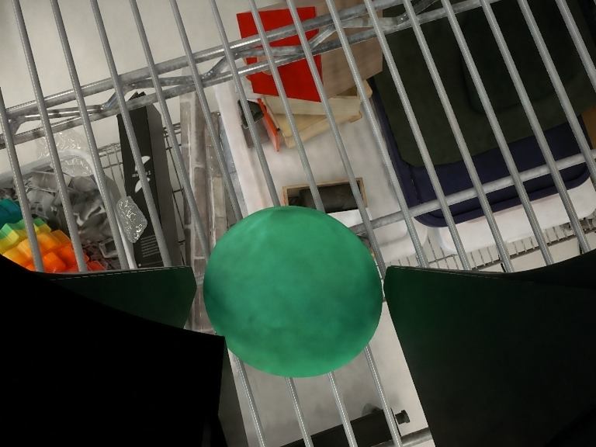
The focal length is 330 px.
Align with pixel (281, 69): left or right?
left
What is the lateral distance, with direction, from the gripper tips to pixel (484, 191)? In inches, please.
3.9 to the right
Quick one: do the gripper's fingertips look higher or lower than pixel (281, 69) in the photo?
lower
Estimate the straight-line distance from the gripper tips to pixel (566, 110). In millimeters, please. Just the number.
170
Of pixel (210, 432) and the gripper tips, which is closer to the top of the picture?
the gripper tips
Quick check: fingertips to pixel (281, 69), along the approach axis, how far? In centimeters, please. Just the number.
31.5
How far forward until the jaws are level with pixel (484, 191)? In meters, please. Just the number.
0.058
